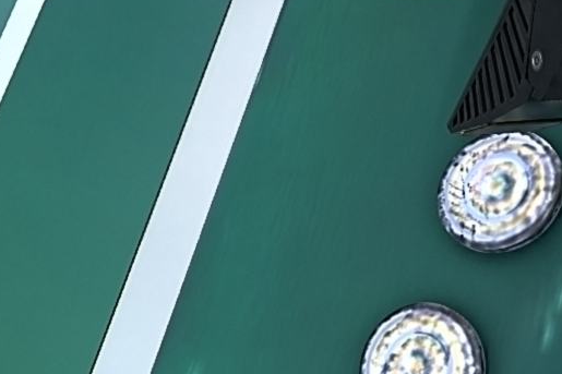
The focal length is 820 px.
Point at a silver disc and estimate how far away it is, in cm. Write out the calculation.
Position in the image: (492, 169)
Edges: (454, 238), (548, 143)
Apparent size = sqrt((548 - 454)**2 + (238 - 143)**2) = 134 px
True size ~ 4.7 cm
Distance from the camera = focal length * true size / apparent size = 820 * 4.7 / 134 = 28.8 cm
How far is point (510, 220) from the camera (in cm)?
28.8
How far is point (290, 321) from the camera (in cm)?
33.9
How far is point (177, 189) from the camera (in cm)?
41.1
